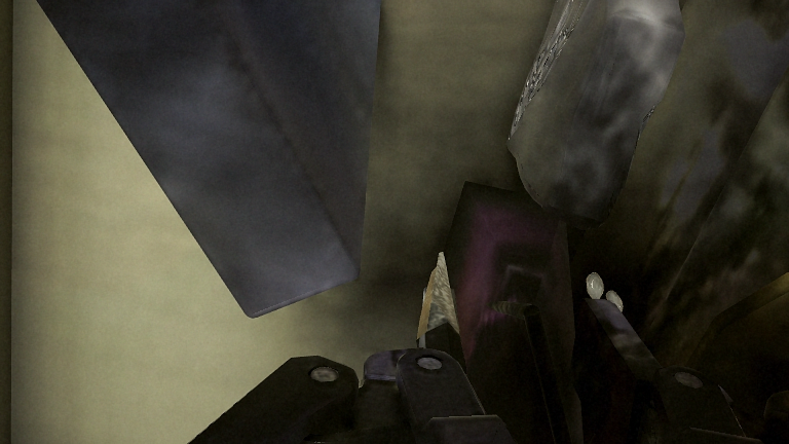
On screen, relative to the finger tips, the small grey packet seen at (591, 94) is higher.
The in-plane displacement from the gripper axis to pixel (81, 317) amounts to 15.0 cm to the left and 4.3 cm down.
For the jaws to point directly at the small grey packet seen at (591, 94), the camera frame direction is up.
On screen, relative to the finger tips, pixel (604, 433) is lower.
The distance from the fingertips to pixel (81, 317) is 18.1 cm.
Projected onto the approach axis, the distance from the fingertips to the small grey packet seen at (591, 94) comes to 1.8 cm.
